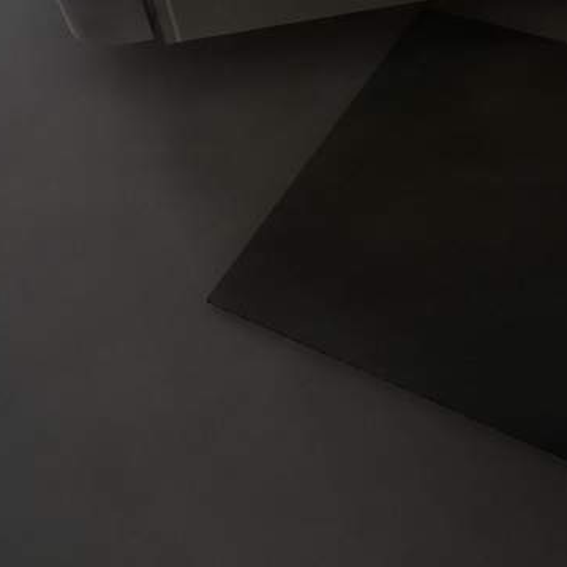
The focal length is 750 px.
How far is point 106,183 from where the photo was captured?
0.193m

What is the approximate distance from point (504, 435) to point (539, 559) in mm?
24

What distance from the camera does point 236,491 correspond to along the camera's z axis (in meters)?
0.140

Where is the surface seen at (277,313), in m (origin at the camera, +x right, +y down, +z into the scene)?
(-0.001, 0.007, 0.161)

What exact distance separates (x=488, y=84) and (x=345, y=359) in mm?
87

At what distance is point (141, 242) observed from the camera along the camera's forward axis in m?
0.180

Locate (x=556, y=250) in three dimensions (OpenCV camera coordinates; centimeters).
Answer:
(5.9, -0.7, 16.0)

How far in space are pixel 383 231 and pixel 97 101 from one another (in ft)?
0.303

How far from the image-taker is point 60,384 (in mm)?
160

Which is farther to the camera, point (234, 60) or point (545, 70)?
point (234, 60)

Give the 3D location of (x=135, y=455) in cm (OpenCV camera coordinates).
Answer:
(-2.9, 3.4, 14.7)

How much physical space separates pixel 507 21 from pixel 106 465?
0.514 feet

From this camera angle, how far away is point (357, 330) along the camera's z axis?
0.510ft

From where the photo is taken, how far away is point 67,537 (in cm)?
13.9

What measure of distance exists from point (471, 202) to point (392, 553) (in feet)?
0.269

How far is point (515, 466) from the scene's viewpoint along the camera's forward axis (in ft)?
0.443

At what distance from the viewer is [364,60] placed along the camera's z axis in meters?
0.207

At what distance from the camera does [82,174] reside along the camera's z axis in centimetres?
19.6

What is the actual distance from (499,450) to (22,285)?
11.3cm
